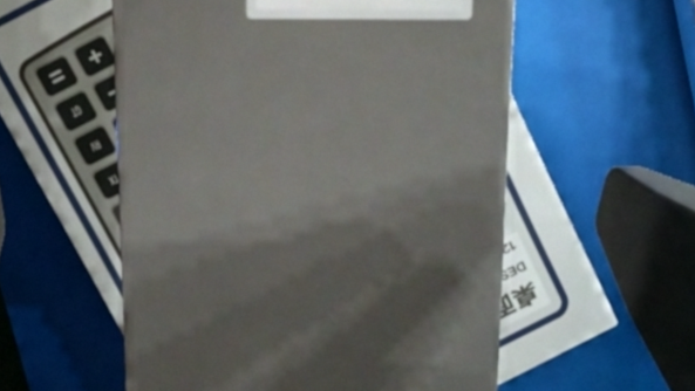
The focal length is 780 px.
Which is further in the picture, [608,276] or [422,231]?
[608,276]

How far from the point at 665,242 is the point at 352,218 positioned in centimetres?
4.5

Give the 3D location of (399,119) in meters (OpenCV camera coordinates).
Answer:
(0.008, -0.012, 0.123)

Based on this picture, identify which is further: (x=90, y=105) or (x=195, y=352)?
(x=90, y=105)

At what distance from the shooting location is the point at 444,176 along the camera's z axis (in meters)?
0.126

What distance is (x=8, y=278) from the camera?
261 mm

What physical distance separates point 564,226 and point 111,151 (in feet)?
0.449

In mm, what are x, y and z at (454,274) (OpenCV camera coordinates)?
(17, 13, 129)

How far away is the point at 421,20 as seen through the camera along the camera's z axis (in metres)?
0.121

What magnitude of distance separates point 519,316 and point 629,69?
0.098 metres

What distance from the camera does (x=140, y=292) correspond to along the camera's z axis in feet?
0.393

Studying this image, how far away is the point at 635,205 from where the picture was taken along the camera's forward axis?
0.107m

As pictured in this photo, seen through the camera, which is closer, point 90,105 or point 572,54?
point 90,105

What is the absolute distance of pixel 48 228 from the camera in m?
0.261

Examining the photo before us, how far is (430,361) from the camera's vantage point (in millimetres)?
131

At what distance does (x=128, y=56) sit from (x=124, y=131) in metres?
0.011

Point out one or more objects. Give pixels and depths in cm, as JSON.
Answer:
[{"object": "small box", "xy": [307, 4], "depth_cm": 11.7}]

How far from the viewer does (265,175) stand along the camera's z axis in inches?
4.75
